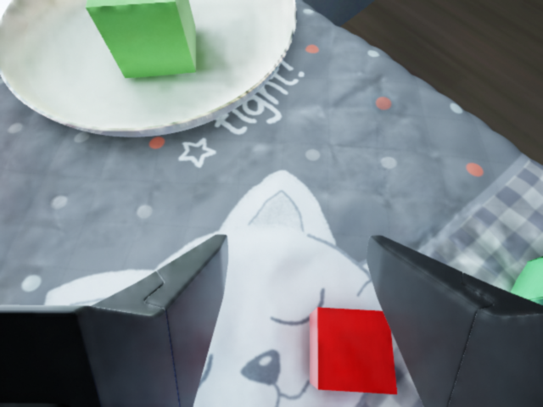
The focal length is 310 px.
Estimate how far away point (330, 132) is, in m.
0.201
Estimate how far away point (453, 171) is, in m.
0.187
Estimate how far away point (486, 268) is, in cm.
16.2
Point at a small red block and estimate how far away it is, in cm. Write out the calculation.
Pixel: (338, 349)
Edges: (309, 350), (392, 350)
Apparent span = 392 - 309 = 83 px
True span ≈ 3.5 cm
Depth = focal length · true span / apparent span = 310 · 3.5 / 83 = 13.1 cm
